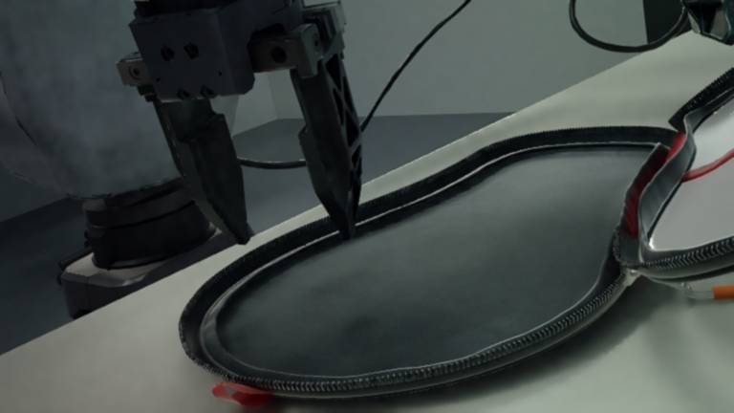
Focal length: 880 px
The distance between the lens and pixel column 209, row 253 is 65 cm.
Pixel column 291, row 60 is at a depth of 29 cm.
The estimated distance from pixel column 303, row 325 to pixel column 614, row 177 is 19 cm.
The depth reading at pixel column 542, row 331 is 27 cm.
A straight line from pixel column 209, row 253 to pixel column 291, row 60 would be 37 cm long.
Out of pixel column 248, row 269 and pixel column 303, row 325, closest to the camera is pixel column 303, row 325.
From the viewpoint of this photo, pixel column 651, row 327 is 29 cm away.
